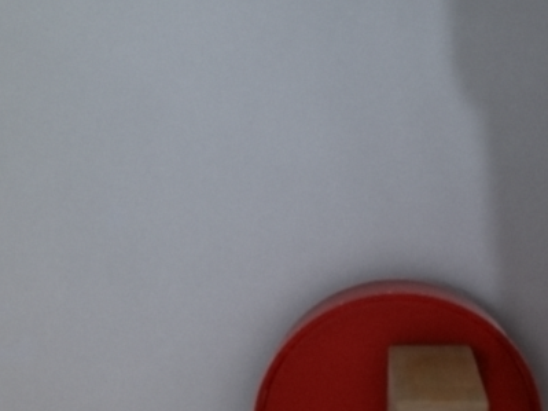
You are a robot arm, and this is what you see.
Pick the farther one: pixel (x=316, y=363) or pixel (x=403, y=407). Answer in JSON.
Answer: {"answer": "pixel (x=316, y=363)"}
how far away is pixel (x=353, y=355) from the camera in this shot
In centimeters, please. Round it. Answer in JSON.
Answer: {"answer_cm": 22}
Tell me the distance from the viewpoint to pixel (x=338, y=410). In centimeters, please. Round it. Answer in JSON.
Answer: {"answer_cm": 22}
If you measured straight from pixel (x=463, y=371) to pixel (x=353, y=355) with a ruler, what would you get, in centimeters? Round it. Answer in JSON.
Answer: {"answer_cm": 3}
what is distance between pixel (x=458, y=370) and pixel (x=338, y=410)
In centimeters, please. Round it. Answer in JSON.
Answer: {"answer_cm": 3}
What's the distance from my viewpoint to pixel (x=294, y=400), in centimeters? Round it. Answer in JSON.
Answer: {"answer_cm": 22}
